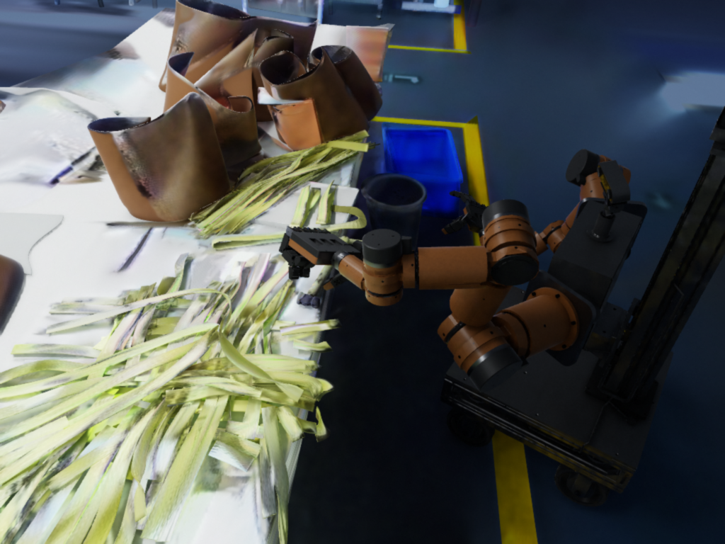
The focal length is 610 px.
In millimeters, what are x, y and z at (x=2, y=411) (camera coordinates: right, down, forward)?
(-713, 277, 1201)

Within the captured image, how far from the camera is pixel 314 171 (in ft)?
6.33

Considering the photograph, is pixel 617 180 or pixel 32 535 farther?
pixel 617 180

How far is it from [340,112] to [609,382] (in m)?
1.21

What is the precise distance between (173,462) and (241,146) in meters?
1.05

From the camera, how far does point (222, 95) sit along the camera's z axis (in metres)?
2.12

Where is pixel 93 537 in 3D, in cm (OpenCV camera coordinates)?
(-45.0, 44.4, 101.5)

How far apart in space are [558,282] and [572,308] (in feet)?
0.26

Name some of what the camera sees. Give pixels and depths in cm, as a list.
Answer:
- brown curled sheet [176,149]: 161.8 cm
- yellow-green strip [224,210]: 175.1 cm

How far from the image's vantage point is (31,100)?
2.07 meters

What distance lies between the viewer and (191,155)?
65.57 inches

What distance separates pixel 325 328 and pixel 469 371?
350mm

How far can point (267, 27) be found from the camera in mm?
2214

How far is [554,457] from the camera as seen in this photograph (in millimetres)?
1856

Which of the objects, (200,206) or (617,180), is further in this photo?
(200,206)

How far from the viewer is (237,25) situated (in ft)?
7.09

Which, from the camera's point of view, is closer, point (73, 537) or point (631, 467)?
point (73, 537)

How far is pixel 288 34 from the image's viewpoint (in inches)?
83.63
